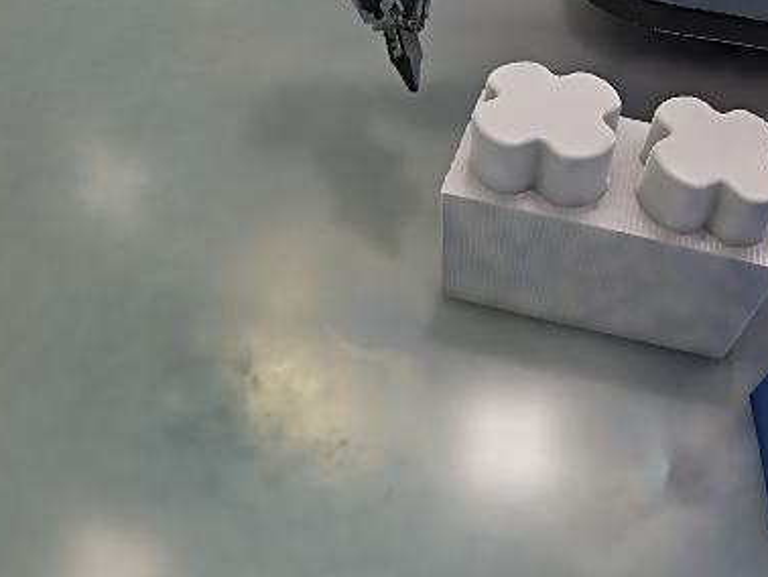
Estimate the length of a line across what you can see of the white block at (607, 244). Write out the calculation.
Actual size ≈ 20.8 cm
Edge pixels: (588, 328), (636, 120)
Apparent size = √((636 − 588)² + (328 − 120)²) = 213 px
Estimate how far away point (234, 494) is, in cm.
50.7
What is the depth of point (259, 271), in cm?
65.7
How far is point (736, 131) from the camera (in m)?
0.50
